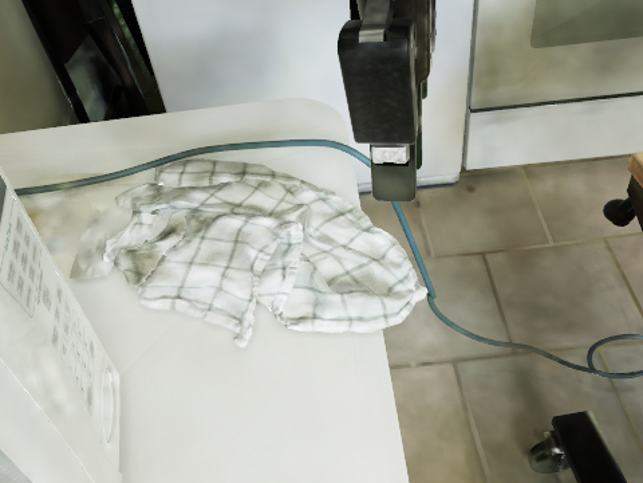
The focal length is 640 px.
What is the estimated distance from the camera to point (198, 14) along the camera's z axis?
135.1cm

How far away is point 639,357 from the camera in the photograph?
4.551ft

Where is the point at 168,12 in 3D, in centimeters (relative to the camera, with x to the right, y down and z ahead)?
(-32.5, -48.3, 134.5)

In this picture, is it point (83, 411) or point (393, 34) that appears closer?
point (393, 34)

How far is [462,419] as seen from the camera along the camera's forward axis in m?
1.323

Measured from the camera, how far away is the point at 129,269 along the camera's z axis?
65.3cm

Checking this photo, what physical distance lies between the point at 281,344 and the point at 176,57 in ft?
3.346

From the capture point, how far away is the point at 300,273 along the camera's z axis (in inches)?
24.79

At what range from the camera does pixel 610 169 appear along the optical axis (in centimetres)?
180.9

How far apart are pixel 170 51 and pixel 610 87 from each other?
108.6 cm

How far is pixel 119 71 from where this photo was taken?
1773 mm

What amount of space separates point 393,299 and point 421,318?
935 mm

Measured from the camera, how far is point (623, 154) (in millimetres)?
1847

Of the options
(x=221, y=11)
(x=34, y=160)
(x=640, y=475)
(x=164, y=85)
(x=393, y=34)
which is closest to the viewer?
(x=393, y=34)

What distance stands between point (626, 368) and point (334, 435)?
3.534 feet

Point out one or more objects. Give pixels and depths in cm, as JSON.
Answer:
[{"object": "white checked cloth", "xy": [359, 269], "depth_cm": 63.0}, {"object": "cable", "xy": [430, 295], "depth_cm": 90.4}]

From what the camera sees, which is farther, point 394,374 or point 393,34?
point 394,374

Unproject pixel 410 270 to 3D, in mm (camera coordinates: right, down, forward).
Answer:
(87, 28, 623)
